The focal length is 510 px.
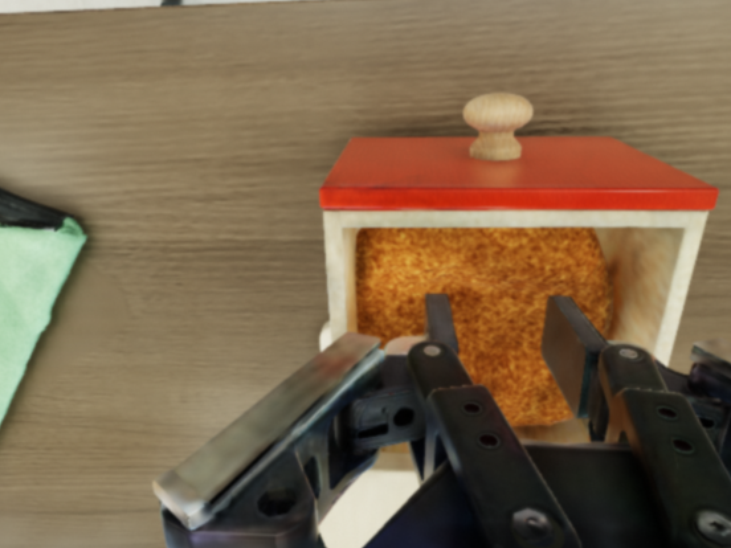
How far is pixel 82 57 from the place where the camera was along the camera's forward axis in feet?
0.771

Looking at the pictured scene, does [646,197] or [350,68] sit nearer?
[646,197]

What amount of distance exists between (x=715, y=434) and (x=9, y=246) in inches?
11.89

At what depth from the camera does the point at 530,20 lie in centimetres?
21.3

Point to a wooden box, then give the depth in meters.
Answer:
(616, 188), 0.143 meters

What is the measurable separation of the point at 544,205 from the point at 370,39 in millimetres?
121

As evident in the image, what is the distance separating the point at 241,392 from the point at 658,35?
27.5 cm

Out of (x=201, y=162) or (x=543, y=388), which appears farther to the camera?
(x=201, y=162)

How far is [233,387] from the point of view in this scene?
30.2 centimetres

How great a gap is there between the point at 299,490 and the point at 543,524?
37 mm

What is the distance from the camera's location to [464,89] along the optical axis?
0.226 meters

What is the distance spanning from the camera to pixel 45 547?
0.373 m

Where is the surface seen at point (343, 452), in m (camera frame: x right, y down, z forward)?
(-0.005, 0.043, 0.123)

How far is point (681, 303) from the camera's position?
0.513ft

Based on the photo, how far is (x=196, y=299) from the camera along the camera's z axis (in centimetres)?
28.1

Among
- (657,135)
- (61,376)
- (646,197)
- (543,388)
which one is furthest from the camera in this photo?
(61,376)

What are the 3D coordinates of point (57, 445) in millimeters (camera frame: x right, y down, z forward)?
(-195, 109, 332)

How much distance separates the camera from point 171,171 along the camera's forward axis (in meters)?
0.253
